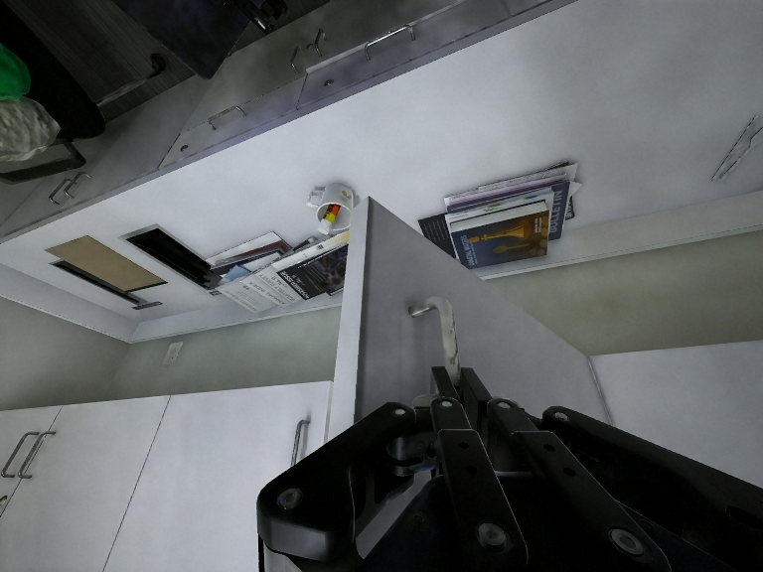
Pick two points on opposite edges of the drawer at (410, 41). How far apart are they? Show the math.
Actual size ≈ 43.9 cm
Opposite edges: (303, 88), (500, 3)
Size in the image = √((500 − 303)² + (88 − 3)²) = 215 px
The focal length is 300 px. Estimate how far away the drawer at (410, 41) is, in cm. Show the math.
Distance from the camera = focal length × actual size ÷ size in the image = 300 × 43.9 ÷ 215 = 61.3 cm
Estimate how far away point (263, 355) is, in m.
1.13
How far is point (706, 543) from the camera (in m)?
0.07
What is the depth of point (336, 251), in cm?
95.0
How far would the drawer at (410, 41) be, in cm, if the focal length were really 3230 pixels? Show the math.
Distance from the camera = focal length × actual size ÷ size in the image = 3230 × 43.9 ÷ 215 = 659.5 cm
